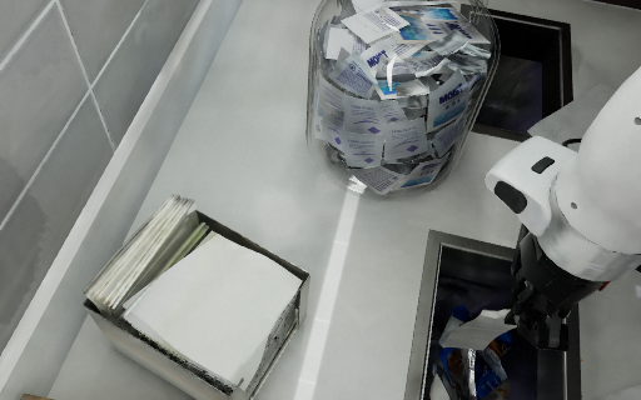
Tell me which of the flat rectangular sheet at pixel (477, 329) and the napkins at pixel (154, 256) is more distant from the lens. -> the flat rectangular sheet
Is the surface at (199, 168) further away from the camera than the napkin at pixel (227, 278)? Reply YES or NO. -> YES
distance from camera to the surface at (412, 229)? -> 71.8 cm
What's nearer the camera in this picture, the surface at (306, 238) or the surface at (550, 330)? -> the surface at (550, 330)
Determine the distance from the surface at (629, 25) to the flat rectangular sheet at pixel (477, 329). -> 64.9 cm
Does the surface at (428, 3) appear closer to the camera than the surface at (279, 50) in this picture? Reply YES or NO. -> YES
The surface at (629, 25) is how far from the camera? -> 97.1 cm
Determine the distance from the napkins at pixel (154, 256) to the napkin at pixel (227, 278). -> 7.3 cm
